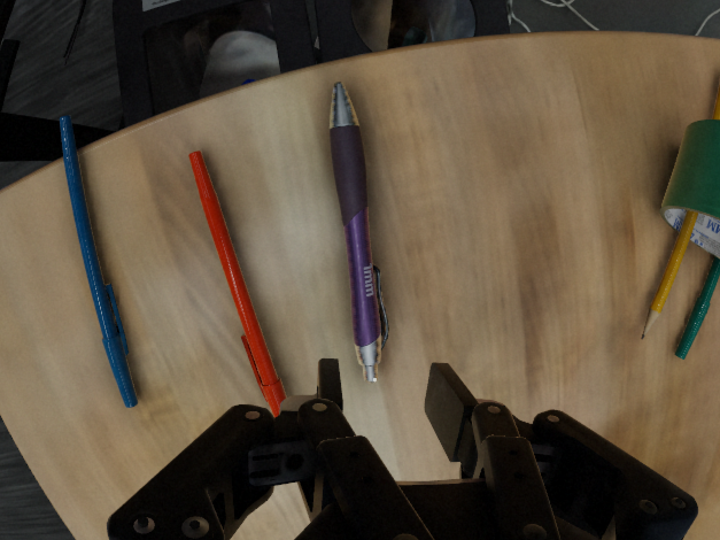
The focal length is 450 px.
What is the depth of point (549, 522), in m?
0.073
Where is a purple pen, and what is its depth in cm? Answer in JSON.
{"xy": [350, 182], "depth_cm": 17.7}
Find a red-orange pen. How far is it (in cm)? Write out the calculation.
Position in the image: (227, 265)
Edges: (192, 152), (270, 384)
Span in the image = √((270 − 192)² + (384 − 152)²) = 245 px
Actual span ≈ 11.3 cm
Distance = focal length × actual span ÷ span in the image = 450 × 11.3 ÷ 245 = 20.8 cm
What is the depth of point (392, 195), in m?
0.193
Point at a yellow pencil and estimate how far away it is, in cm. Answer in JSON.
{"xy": [667, 285], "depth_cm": 19.4}
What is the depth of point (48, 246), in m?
0.198
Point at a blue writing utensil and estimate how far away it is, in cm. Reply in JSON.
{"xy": [77, 202], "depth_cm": 18.4}
